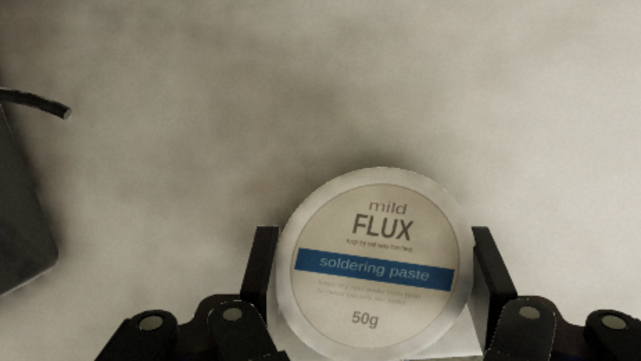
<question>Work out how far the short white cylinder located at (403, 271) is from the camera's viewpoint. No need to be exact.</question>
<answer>0.18 metres</answer>
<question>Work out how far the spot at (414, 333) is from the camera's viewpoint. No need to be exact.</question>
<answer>0.18 metres</answer>
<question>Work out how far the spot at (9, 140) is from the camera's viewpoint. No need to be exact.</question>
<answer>0.21 metres</answer>
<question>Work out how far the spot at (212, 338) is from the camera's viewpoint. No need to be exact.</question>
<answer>0.15 metres</answer>
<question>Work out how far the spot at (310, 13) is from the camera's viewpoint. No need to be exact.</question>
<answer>0.21 metres</answer>
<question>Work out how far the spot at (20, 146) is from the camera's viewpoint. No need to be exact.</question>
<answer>0.22 metres</answer>
